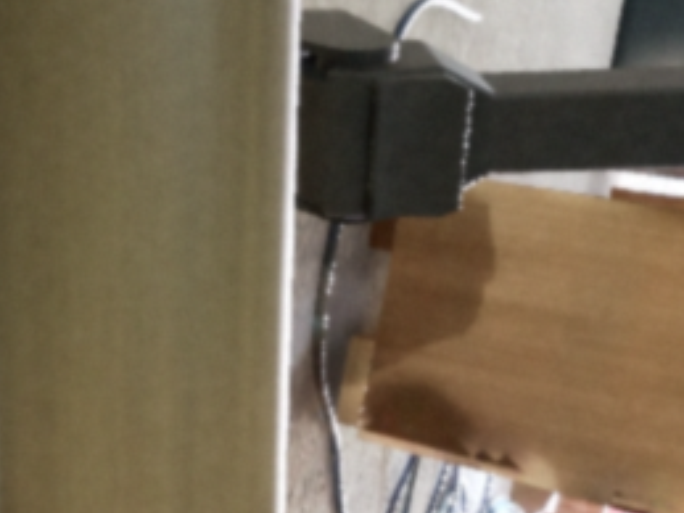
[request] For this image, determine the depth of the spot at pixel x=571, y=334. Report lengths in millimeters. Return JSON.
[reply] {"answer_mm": 992}
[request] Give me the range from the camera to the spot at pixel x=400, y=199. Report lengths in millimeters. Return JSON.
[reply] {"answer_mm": 499}
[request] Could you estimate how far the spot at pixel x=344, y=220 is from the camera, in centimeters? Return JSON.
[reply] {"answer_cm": 51.7}
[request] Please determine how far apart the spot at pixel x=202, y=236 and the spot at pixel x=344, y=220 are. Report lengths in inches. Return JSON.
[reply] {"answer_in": 16.9}
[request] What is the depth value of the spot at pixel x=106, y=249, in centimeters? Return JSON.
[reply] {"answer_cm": 8.7}
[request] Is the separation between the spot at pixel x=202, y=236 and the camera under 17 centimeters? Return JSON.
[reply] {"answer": true}
